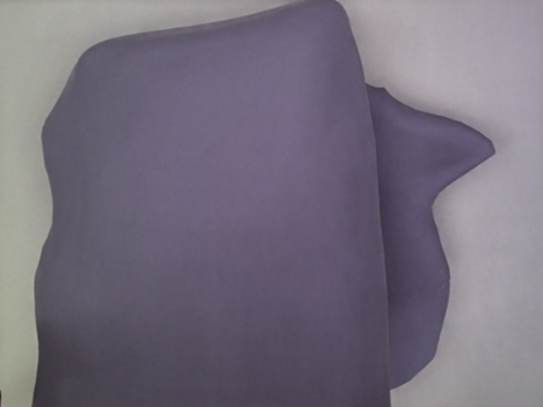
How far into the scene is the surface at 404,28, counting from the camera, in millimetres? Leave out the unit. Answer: 146
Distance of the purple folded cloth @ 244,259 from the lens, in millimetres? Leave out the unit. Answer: 106
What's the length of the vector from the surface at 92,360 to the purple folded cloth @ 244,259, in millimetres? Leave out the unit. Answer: 33
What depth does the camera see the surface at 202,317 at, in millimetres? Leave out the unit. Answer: 106
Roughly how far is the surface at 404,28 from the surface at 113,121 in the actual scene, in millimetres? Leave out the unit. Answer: 75
